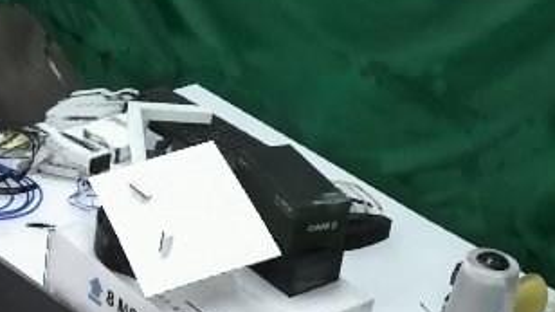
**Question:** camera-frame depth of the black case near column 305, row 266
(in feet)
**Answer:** 7.9 feet

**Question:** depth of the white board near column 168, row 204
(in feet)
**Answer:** 8.0 feet

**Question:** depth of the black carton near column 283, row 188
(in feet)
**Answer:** 7.9 feet

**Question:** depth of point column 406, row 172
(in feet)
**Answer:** 10.0 feet

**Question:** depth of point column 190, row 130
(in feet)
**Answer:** 10.1 feet

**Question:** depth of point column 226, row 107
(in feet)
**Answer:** 10.7 feet

